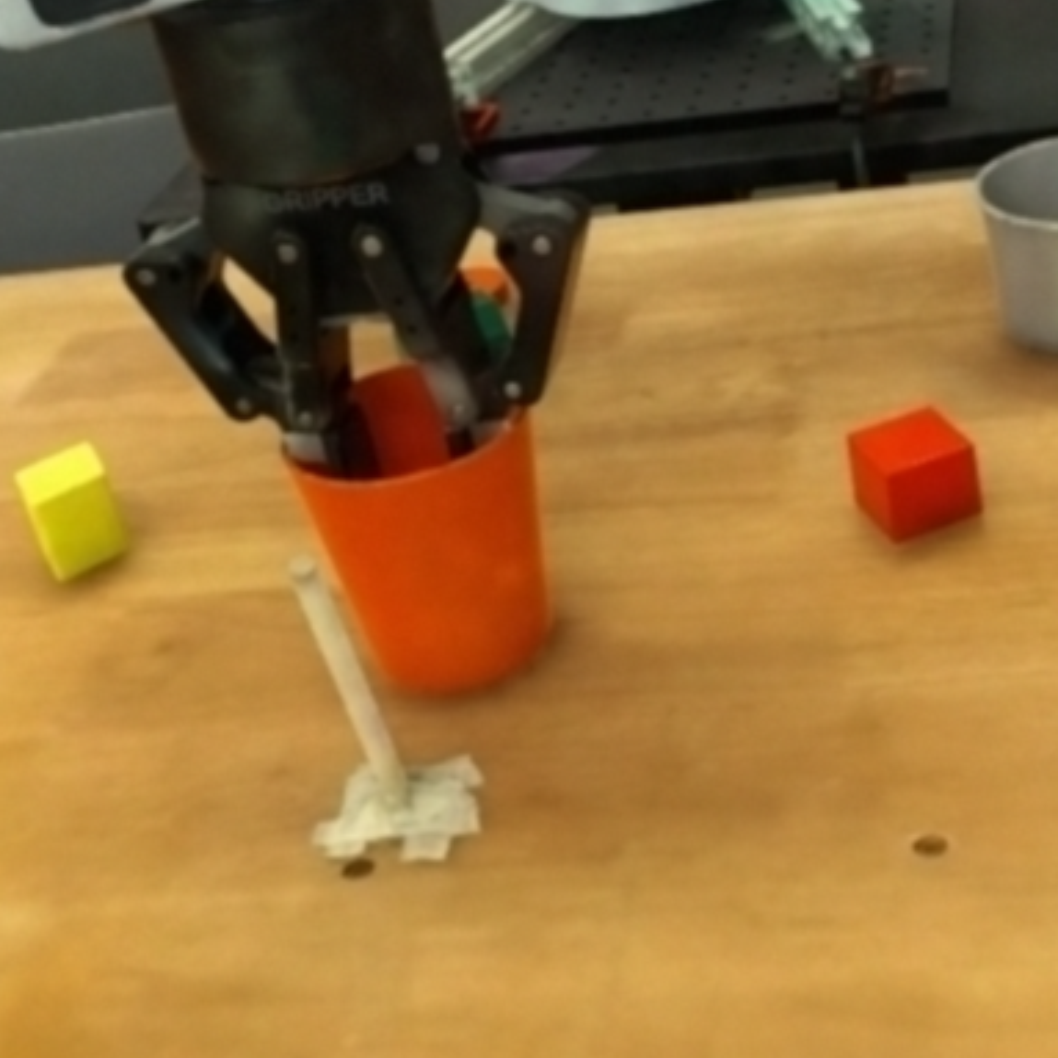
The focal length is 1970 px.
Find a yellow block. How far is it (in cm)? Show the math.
Location: (70, 501)
Edges: (52, 457), (95, 565)
Span in pixels = sqrt((95 - 52)**2 + (565 - 457)**2) = 116 px
Physical span ~ 4.3 cm
Depth = focal length * physical span / span in pixels = 1970 * 4.3 / 116 = 73.0 cm
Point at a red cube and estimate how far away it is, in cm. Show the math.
Location: (910, 495)
Edges: (894, 417), (934, 530)
Span in pixels = sqrt((934 - 894)**2 + (530 - 417)**2) = 120 px
Physical span ~ 4.1 cm
Depth = focal length * physical span / span in pixels = 1970 * 4.1 / 120 = 67.3 cm
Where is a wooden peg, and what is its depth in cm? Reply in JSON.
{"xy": [377, 783], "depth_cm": 57.6}
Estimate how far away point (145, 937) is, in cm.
53.7
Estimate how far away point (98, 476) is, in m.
0.706
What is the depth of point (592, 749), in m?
0.579
